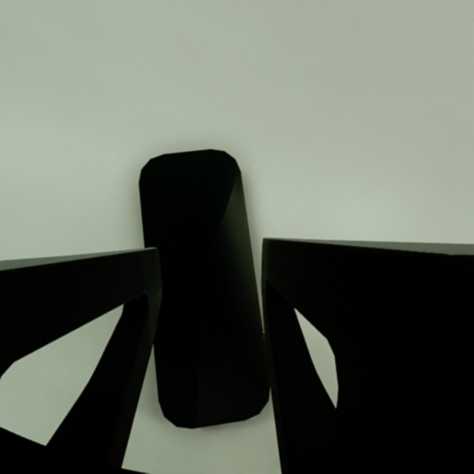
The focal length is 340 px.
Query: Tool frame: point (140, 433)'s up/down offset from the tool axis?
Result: down 0.088 meters
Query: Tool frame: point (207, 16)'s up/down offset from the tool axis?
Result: up 0.081 meters
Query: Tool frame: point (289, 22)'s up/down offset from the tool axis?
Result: up 0.078 meters
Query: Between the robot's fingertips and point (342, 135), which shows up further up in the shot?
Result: point (342, 135)
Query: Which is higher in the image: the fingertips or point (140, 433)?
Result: the fingertips
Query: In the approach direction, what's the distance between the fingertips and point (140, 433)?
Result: 0.019 meters
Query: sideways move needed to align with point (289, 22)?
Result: right 0.033 meters
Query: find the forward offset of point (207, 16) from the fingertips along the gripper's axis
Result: 0.119 meters
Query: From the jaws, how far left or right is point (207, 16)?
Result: left 0.008 meters
